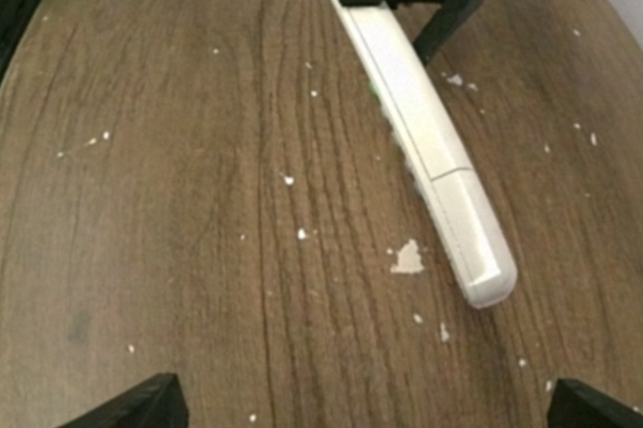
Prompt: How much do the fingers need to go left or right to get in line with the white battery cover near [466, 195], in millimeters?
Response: right by 26 mm

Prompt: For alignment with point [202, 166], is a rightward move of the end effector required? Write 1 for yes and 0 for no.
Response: 0

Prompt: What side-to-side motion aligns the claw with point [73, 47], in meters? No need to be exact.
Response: left by 0.20 m

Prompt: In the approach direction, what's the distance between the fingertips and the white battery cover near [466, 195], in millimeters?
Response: 38 mm

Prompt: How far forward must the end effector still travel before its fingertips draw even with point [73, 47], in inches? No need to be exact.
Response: 8 in

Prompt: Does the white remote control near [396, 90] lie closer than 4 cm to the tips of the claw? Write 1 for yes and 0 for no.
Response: 0

